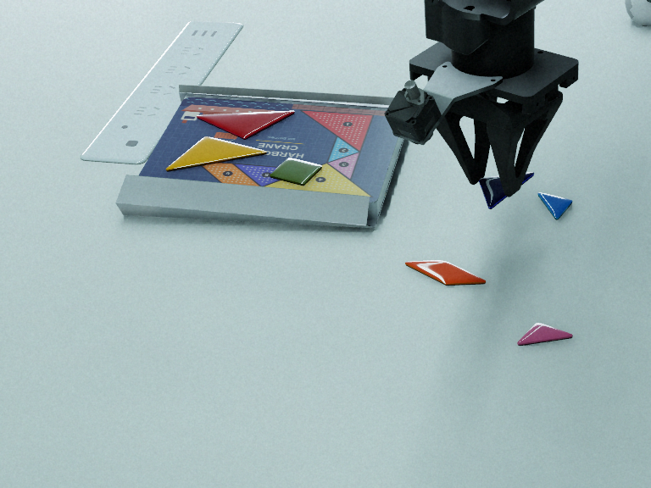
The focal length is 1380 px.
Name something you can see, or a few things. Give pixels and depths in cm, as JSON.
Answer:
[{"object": "white power strip", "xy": [102, 145], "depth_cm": 119.8}, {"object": "tangram puzzle", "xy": [236, 191], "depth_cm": 107.0}]

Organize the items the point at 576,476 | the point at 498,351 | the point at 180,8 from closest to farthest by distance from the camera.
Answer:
the point at 576,476, the point at 498,351, the point at 180,8

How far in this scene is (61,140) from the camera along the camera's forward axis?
121.5 centimetres

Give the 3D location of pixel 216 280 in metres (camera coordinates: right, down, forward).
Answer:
(-0.080, 0.026, 1.015)

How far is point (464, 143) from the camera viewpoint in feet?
3.245

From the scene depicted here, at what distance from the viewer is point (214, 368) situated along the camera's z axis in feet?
3.040

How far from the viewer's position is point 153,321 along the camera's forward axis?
3.205 ft

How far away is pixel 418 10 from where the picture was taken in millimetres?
1397

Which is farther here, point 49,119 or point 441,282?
point 49,119

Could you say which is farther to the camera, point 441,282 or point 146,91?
point 146,91

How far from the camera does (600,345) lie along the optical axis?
0.920 metres

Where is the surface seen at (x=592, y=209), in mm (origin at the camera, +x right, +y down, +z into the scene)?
(205, -26, 1061)

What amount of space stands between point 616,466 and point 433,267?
23.6 centimetres

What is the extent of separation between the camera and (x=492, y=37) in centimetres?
91.4

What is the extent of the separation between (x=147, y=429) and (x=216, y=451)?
52 millimetres

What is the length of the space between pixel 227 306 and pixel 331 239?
0.358ft

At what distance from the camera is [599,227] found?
1040 millimetres

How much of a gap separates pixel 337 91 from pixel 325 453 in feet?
1.607
